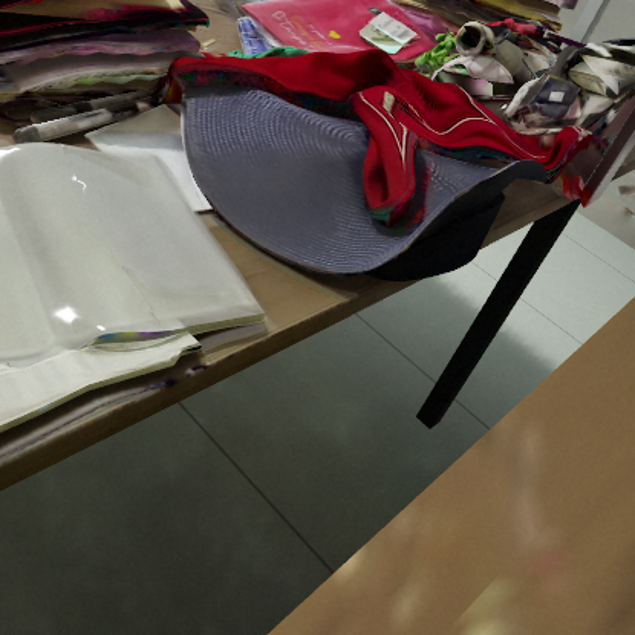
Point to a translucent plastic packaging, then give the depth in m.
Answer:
[28, 245], 0.458 m

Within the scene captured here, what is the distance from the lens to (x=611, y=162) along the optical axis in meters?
0.786

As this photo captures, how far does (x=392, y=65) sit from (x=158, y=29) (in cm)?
25.8

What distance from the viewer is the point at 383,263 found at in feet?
1.757

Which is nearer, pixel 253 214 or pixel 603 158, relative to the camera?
pixel 253 214

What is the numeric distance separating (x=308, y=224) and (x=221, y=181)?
0.284 feet

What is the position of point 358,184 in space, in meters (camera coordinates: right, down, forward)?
(0.039, -0.126, 0.623)

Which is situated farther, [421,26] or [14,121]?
[421,26]

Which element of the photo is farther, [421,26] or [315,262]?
[421,26]

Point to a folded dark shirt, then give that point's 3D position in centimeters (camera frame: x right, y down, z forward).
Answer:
(25, 32), at (-26.9, -26.3, 60.5)

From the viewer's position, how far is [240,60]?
26.41 inches

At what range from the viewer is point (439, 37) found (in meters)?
0.876

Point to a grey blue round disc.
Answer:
(250, 138)

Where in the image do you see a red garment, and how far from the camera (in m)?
[442, 109], 0.770 m

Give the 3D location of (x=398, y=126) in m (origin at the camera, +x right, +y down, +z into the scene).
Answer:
(0.079, -0.186, 0.640)

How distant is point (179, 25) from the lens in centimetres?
65.7

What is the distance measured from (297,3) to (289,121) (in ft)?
1.220

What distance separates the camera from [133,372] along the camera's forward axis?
41.1cm

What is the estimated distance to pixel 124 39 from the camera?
642 millimetres

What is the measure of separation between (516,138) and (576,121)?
0.067 metres

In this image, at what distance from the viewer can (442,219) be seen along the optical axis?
568 mm
